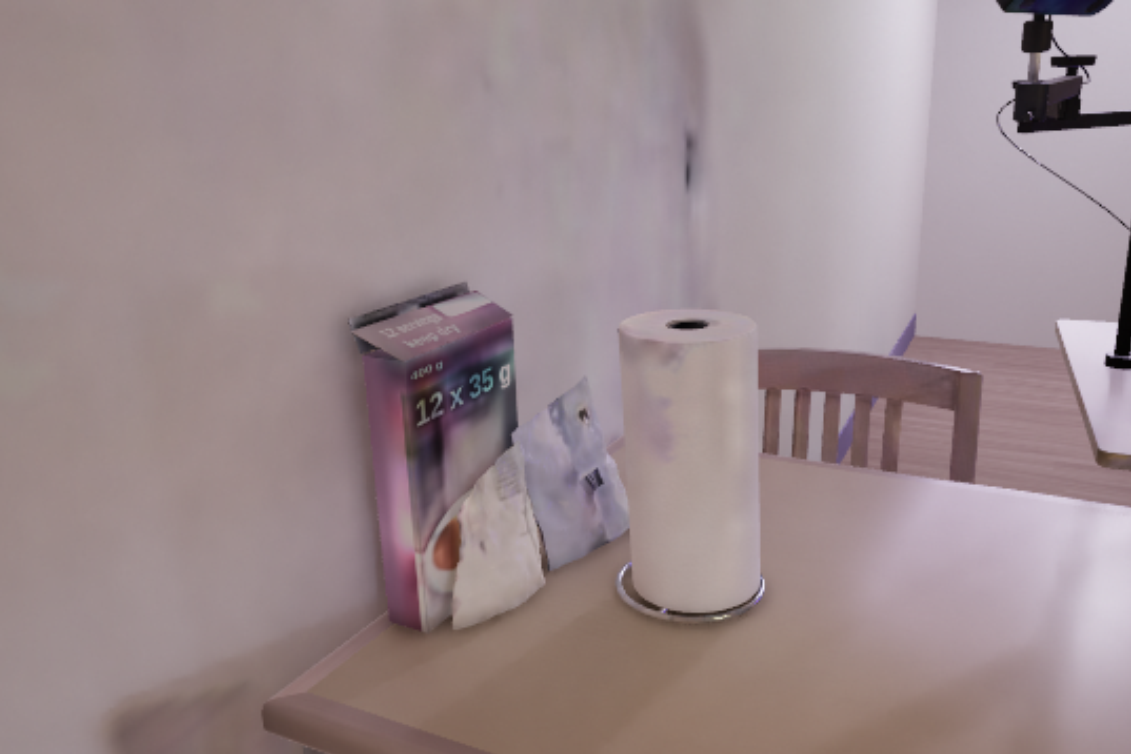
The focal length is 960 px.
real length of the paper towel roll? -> approximately 29.8 cm
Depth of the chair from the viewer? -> approximately 138.6 cm
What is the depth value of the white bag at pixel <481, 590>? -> approximately 94.7 cm
